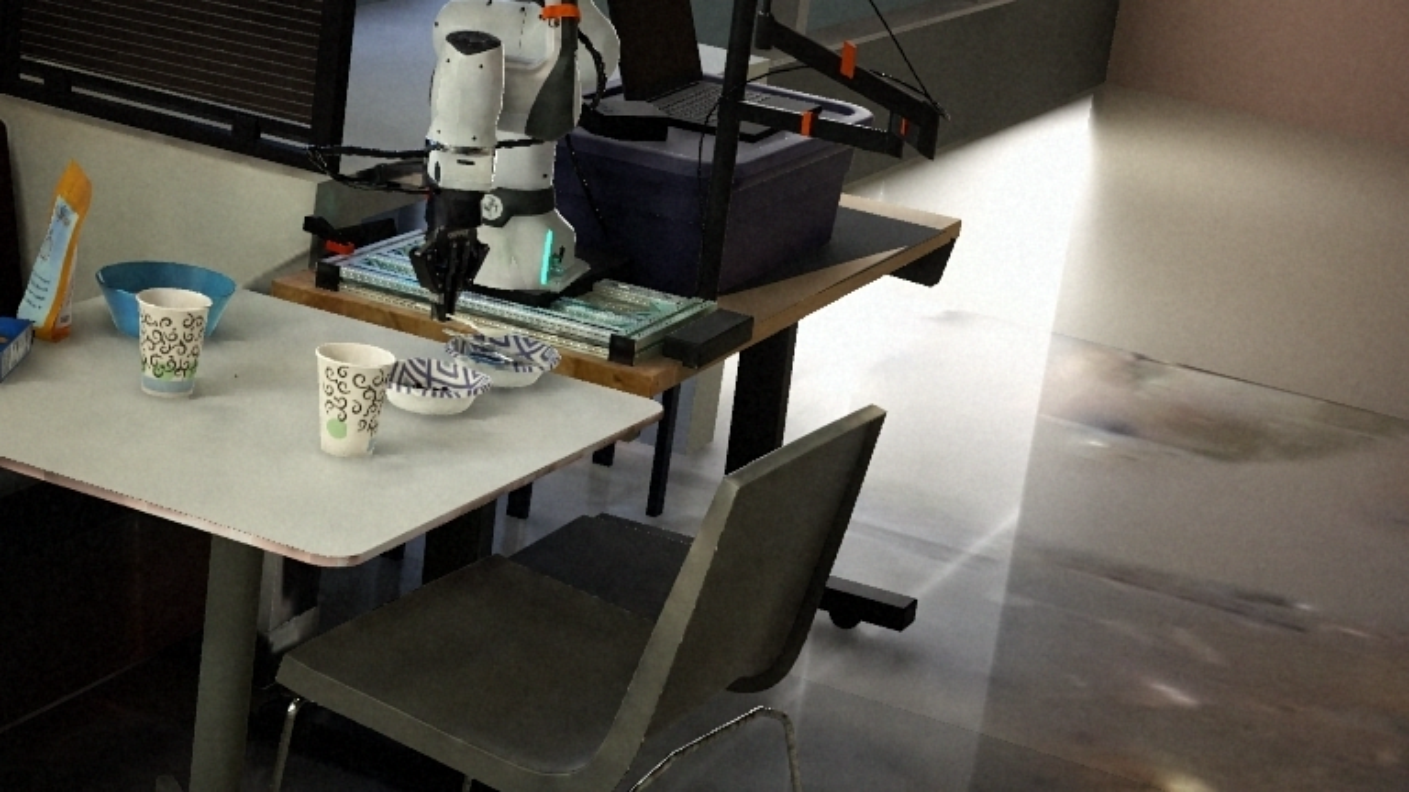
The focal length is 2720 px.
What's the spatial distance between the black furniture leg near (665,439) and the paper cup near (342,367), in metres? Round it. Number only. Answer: 2.2
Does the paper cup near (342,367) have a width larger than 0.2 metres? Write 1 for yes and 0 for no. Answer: 0
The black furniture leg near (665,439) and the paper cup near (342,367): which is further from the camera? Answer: black furniture leg
